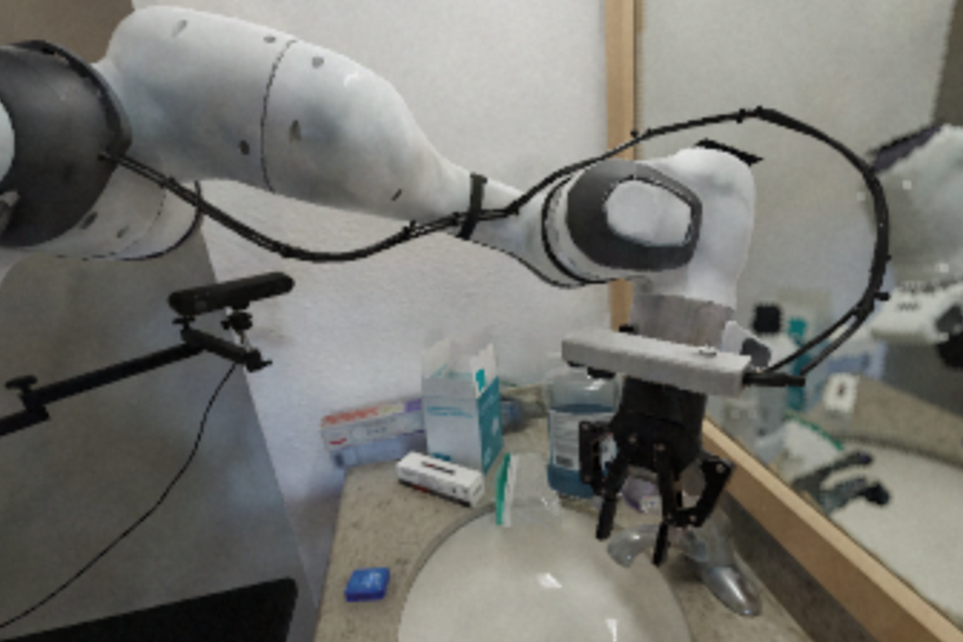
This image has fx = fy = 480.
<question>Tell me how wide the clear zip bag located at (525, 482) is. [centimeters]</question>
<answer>10.1</answer>
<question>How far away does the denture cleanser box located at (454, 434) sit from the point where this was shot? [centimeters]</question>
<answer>82.1</answer>
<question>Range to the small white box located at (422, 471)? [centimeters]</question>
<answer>80.1</answer>
